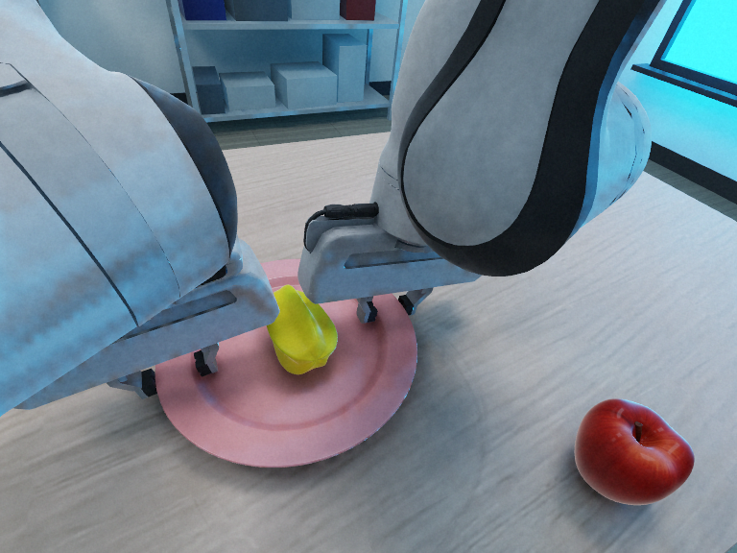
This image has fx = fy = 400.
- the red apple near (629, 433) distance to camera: 0.292m
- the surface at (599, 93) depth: 0.146m
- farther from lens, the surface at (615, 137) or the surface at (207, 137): the surface at (615, 137)
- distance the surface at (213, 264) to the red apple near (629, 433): 0.311m
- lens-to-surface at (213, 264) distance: 0.167m
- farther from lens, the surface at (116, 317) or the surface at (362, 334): the surface at (362, 334)
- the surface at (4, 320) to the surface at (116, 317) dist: 0.031m
